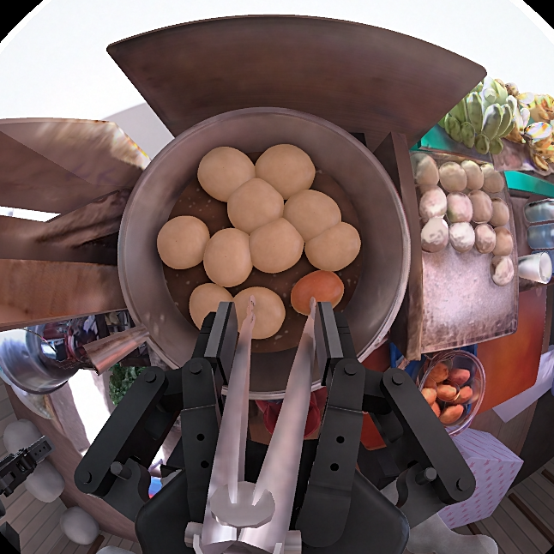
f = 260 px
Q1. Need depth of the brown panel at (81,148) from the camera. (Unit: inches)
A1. 8.2

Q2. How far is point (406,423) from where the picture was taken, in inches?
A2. 2.8

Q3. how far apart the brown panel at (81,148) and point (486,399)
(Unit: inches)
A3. 45.5

